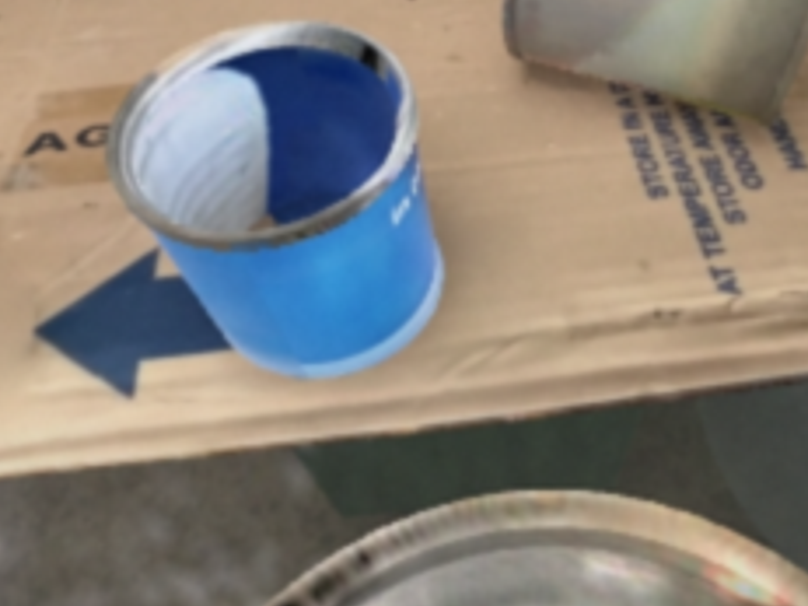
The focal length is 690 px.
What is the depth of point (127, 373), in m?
0.187
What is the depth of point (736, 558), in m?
0.064
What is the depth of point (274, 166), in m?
0.207
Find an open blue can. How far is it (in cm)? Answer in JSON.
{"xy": [351, 204], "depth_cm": 13.8}
